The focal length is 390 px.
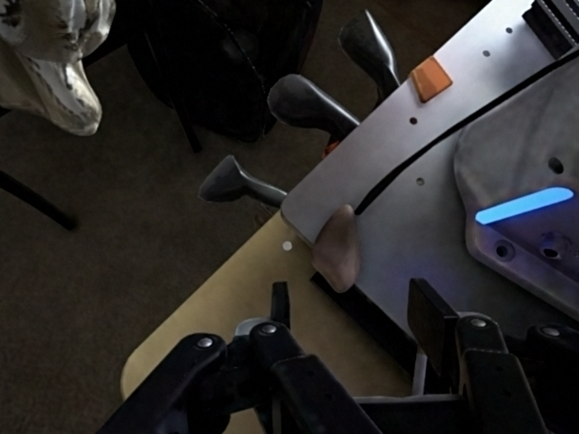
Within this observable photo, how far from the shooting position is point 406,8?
1323mm

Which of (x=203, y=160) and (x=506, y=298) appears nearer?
(x=506, y=298)

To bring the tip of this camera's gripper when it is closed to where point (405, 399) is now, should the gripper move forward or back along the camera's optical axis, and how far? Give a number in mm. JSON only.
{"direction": "back", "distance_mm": 75}

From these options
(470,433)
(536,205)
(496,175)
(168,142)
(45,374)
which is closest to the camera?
(470,433)

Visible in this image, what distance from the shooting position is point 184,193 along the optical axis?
1.099 m

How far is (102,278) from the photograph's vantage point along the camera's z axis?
1.023 meters

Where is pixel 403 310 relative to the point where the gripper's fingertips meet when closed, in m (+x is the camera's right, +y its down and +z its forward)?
(0.057, 0.033, 0.114)

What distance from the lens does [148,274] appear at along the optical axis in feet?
3.389

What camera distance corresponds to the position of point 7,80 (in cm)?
56.4

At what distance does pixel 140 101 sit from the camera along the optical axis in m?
1.166

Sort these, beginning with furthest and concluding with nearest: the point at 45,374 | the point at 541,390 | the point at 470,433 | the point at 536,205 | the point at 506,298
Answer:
the point at 45,374, the point at 506,298, the point at 536,205, the point at 541,390, the point at 470,433

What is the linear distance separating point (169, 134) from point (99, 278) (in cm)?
44.5

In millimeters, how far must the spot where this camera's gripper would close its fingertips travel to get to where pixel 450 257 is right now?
159

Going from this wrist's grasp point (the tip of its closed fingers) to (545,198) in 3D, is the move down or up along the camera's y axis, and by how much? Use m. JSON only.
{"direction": "up", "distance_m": 0.045}

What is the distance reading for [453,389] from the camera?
0.123m

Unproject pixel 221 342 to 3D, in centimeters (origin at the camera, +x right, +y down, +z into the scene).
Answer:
(-2.0, 3.6, 11.2)

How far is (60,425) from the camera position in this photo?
36.46 inches

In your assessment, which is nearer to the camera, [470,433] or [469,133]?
[470,433]

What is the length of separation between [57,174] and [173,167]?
0.317 metres

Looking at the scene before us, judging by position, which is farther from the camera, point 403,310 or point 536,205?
point 403,310

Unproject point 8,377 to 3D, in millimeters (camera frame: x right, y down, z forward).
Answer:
(-681, 389, 946)

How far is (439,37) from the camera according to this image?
1.300 meters

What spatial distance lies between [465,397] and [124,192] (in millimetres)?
1119

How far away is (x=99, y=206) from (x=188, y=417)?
1081 millimetres

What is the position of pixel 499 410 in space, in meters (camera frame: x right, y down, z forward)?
(0.041, 0.038, 0.077)

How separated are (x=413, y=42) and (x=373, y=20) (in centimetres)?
103.1

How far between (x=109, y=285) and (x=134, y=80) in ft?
2.014
